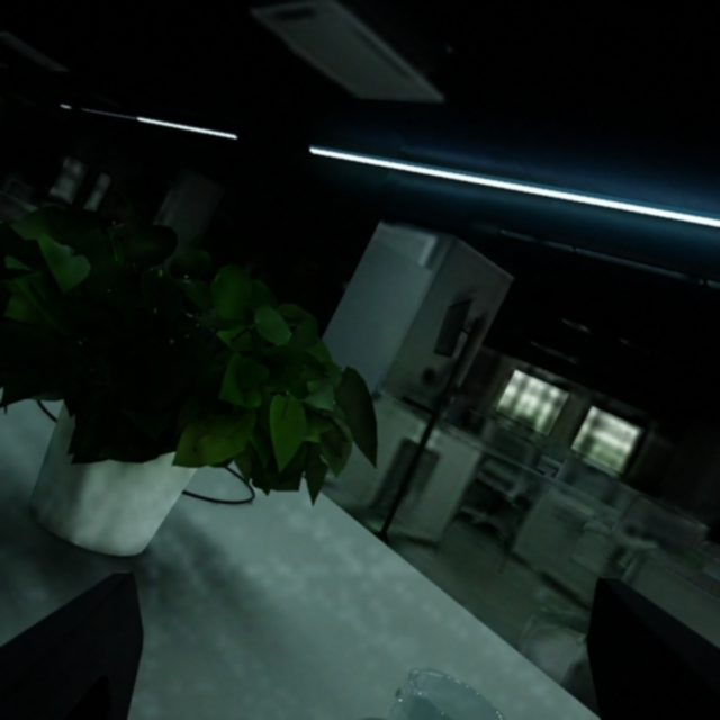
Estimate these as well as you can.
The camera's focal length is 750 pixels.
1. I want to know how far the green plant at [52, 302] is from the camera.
23.2 inches
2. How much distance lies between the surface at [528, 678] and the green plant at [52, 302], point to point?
30.6 inches
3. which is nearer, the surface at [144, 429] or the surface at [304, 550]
The surface at [144, 429]
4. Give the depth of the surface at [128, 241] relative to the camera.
28.3 inches
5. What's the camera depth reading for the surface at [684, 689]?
3.2 inches
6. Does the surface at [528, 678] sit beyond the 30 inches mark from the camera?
Yep
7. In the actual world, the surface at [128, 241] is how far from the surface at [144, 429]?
8.8 inches
